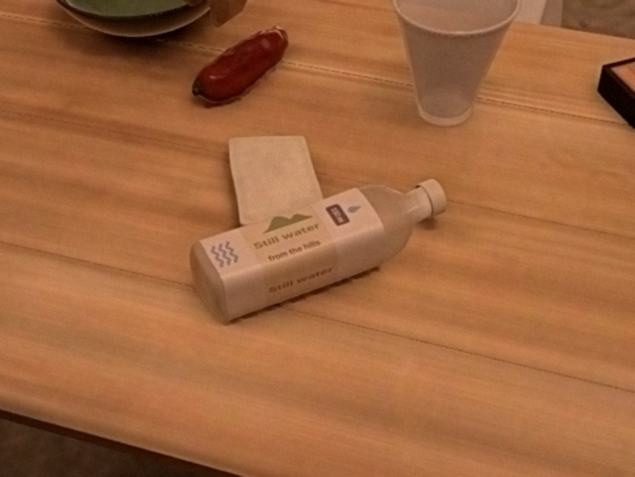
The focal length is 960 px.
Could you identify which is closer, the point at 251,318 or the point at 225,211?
the point at 251,318

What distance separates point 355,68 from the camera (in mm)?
976

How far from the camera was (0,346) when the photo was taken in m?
0.73

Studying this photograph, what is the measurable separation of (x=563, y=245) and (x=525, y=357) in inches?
4.90

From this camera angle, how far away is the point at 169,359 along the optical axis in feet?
2.34

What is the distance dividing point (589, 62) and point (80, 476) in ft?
2.49

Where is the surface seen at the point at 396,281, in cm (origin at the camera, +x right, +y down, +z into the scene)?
(6.3, 3.4, 76.2)

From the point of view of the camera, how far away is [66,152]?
89.3 centimetres

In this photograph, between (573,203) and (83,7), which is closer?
(573,203)

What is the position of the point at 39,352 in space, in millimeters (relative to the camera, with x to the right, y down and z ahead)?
(-210, 86, 722)

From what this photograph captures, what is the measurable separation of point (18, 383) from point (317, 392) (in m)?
0.22

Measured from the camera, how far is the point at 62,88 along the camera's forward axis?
96.7cm

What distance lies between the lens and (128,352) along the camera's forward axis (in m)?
0.72

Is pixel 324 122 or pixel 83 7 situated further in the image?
pixel 83 7

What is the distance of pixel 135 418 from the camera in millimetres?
676

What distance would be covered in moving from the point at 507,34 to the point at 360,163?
0.26 m

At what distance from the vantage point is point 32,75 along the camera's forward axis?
98.6cm
